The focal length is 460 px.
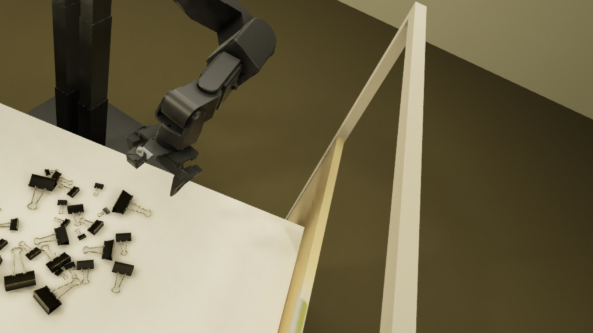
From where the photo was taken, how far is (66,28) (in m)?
1.318

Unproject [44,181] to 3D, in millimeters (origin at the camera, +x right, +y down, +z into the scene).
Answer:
(-565, 34, 1035)

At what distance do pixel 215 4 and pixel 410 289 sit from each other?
29.91 inches

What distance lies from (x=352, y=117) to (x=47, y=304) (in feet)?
2.712

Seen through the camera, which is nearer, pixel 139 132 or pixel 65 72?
pixel 139 132

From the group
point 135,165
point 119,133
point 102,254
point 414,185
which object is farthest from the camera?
point 119,133

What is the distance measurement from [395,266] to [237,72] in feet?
1.861

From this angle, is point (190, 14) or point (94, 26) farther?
point (94, 26)

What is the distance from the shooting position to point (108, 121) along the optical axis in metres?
1.931

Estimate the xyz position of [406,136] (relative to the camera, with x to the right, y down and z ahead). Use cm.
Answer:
(16.7, -4.5, 69.8)

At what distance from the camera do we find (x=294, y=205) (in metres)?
1.572

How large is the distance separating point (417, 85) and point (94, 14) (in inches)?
36.03

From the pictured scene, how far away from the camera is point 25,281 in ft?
2.921

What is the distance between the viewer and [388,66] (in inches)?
43.84

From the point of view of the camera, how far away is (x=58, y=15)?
1.294 metres

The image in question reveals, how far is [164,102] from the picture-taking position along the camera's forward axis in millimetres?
827

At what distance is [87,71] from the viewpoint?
1385mm
